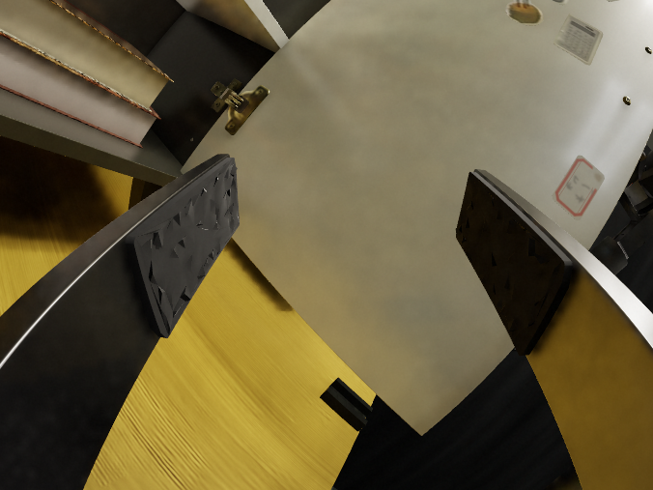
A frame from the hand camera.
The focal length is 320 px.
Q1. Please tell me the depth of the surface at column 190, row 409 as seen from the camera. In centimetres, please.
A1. 24.6 cm, roughly.

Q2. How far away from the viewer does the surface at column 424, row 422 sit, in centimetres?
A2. Maybe 21.1 cm.

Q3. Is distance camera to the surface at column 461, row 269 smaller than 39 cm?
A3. yes

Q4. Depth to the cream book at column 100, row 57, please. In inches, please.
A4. Close to 8.0 in.

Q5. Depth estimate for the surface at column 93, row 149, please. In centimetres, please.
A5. The surface at column 93, row 149 sits about 21.3 cm away.

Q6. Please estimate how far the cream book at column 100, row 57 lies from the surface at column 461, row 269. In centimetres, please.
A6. About 35.8 cm, straight-line.

